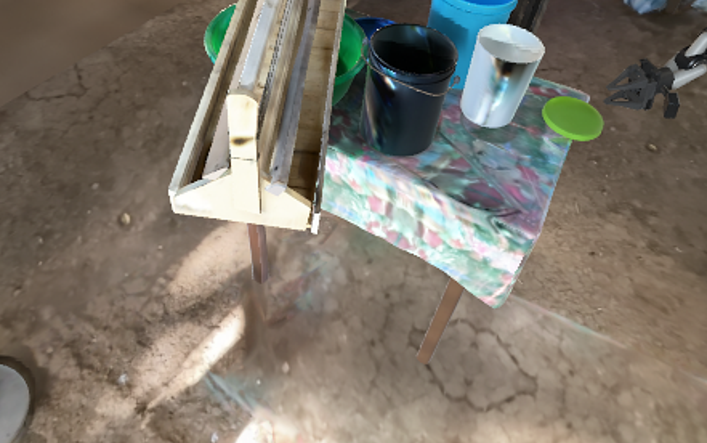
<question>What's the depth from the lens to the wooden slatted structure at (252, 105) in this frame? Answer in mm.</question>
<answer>642</answer>
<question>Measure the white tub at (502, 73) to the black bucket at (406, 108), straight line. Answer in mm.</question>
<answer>218</answer>
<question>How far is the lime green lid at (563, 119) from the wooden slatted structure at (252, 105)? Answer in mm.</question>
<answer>820</answer>
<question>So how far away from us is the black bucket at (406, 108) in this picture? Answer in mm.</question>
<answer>1007</answer>
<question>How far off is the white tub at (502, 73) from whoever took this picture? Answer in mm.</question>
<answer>1067</answer>
